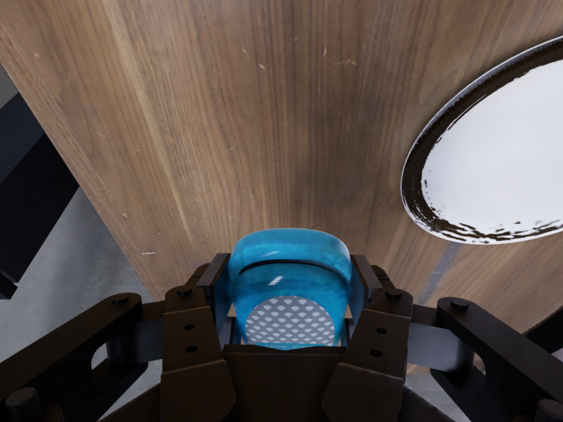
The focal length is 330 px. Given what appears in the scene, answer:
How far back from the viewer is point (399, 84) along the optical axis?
0.947ft

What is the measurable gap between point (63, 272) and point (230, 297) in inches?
46.90

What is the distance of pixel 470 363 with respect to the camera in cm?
9.8

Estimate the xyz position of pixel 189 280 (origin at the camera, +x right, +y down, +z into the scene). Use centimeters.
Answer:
(-3.6, 2.7, 13.1)

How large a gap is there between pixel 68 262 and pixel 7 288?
60.2cm

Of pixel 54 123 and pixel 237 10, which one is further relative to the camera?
pixel 54 123

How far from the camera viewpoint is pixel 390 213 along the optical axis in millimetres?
412

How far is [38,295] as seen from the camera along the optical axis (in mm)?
1047

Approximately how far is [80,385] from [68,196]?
0.752 metres

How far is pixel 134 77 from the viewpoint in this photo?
0.295 metres

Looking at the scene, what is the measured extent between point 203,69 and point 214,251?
274 mm

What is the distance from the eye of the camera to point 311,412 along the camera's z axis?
6.3 cm

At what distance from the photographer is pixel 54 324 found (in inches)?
38.79

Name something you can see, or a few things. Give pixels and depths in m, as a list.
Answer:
- teal rounded box [313,299]: 0.132 m

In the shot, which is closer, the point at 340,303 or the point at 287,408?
the point at 287,408

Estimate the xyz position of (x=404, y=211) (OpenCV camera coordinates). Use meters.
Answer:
(0.152, 0.001, 0.409)

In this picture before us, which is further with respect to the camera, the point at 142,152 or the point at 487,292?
the point at 487,292

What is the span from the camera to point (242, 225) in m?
0.441
